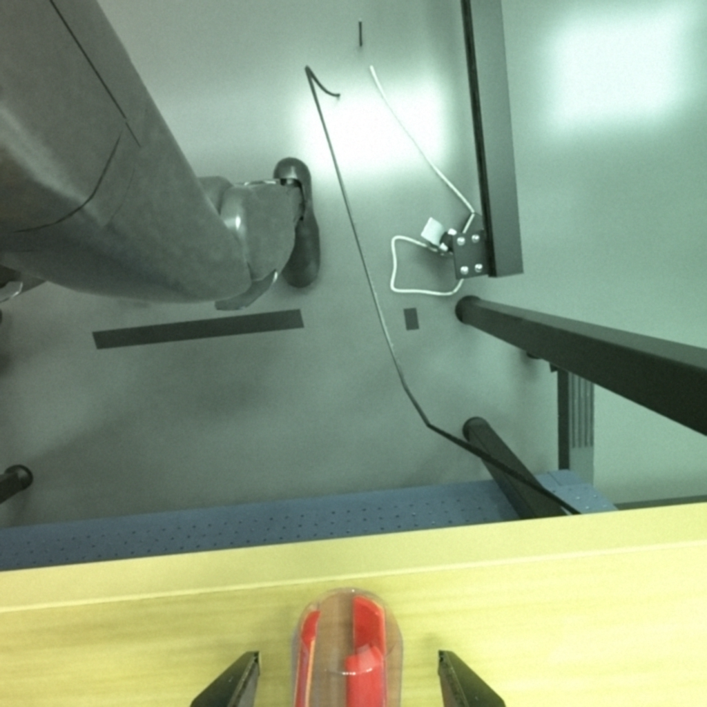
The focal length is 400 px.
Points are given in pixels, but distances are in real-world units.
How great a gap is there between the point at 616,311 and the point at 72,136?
832mm

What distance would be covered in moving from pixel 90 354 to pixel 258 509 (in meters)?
0.43

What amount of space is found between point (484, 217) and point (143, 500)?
82.0 centimetres

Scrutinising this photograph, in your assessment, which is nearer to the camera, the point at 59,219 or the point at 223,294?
the point at 59,219

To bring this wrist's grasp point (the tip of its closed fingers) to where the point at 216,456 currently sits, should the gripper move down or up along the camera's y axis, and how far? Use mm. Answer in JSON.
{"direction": "down", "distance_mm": 131}

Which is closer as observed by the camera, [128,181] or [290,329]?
[128,181]

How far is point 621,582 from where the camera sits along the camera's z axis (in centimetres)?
10.4

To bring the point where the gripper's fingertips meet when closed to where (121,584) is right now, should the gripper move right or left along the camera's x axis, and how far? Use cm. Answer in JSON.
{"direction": "left", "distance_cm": 6.2}

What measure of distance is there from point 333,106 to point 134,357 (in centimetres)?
56.9

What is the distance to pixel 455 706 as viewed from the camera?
0.262ft

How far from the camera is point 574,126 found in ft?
2.22

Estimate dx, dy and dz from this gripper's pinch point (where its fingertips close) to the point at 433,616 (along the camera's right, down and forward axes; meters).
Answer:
(0.022, -0.004, 0.010)

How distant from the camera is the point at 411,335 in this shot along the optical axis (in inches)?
29.46

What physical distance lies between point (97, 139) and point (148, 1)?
28.78 inches

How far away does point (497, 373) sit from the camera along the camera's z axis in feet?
2.50

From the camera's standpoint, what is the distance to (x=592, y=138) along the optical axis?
0.68 meters

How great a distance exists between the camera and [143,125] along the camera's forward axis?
0.18 meters

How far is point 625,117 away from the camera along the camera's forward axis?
2.212ft

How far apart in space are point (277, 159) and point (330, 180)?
0.10 meters

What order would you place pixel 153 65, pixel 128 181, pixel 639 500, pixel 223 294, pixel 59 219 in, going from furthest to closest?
pixel 639 500
pixel 153 65
pixel 223 294
pixel 128 181
pixel 59 219

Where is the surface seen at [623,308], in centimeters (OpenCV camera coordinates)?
(49.1, -8.1, 73.8)

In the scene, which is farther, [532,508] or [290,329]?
[290,329]

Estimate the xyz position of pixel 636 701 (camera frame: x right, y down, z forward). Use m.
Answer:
(0.078, 0.096, 0.111)

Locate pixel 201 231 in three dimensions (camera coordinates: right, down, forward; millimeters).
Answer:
(-91, -73, 243)

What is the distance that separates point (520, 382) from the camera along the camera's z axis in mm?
766

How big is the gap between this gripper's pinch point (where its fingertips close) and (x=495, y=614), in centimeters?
4.0

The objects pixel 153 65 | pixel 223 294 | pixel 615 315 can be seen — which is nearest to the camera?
pixel 223 294
